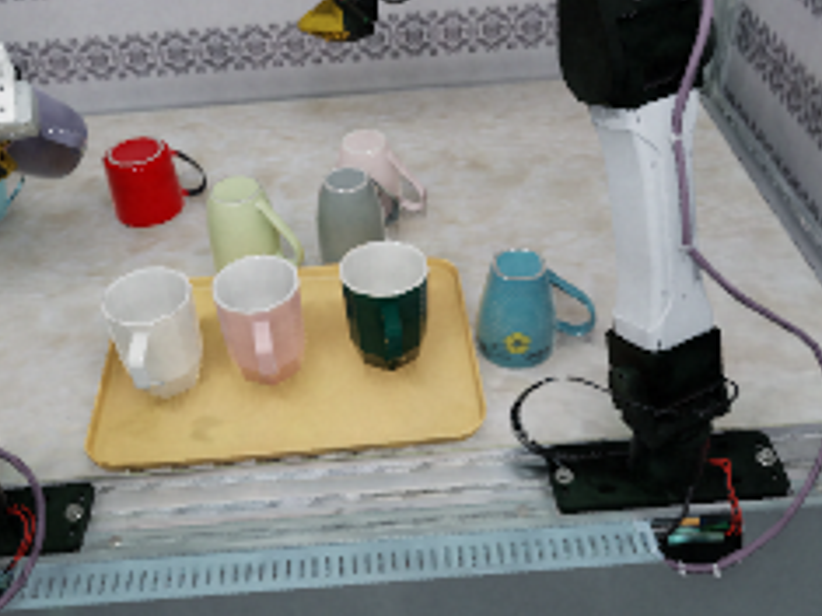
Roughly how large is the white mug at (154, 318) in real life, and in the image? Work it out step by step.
True size ~ 12.5 cm
Edges: (136, 273), (183, 391)
Size in pixels = sqrt((183 - 136)**2 + (391 - 273)**2) = 127 px
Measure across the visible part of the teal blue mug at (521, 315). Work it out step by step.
True size ~ 11.3 cm
Edges: (483, 358), (558, 276)
Size in pixels = sqrt((558 - 483)**2 + (358 - 276)**2) = 111 px
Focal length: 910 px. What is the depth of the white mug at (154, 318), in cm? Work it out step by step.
Distance = focal length * true size / size in pixels = 910 * 12.5 / 127 = 89.6 cm
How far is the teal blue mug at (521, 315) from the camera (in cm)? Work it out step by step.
Distance = focal length * true size / size in pixels = 910 * 11.3 / 111 = 92.6 cm
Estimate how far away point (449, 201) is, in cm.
114.3
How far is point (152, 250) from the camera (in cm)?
110.0
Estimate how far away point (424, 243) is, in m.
1.078
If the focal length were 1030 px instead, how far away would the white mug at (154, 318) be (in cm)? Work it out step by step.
Distance = focal length * true size / size in pixels = 1030 * 12.5 / 127 = 101.4 cm
